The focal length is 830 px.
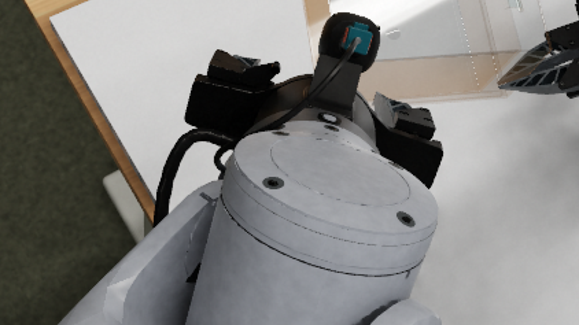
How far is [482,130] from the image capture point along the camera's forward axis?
2.676ft

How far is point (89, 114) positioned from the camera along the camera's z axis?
2.565 feet

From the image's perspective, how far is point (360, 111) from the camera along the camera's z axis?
426 millimetres

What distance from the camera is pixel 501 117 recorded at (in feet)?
2.704

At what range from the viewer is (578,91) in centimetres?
75.4

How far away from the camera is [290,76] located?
2.629 ft

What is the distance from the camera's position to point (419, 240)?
275mm

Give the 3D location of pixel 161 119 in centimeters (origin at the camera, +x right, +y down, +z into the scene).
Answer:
(-11.7, -3.9, 76.6)

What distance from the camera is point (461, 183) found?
794 mm

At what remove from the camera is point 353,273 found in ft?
0.876
